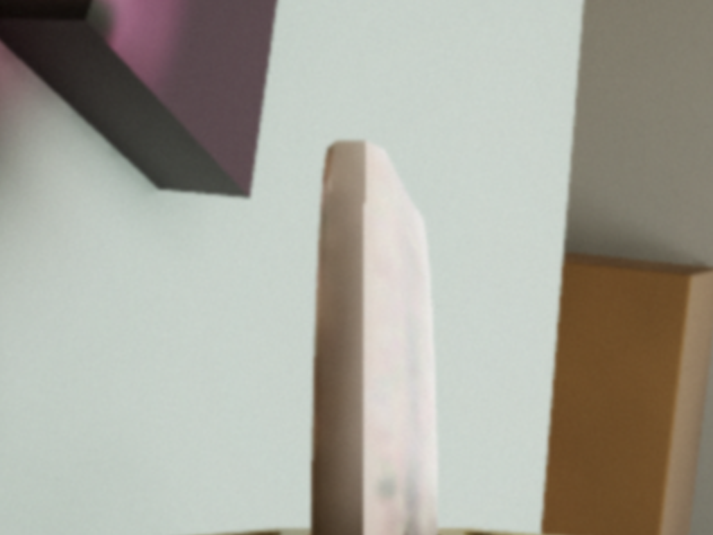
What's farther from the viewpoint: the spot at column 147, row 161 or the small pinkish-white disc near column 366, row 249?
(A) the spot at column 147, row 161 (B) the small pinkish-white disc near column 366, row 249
(A) the spot at column 147, row 161
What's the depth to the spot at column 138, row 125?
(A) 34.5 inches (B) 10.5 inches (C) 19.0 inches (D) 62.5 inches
(B) 10.5 inches
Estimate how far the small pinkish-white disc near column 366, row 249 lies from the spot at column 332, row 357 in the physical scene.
0.6 inches
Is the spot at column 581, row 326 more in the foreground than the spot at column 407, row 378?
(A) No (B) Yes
(A) No
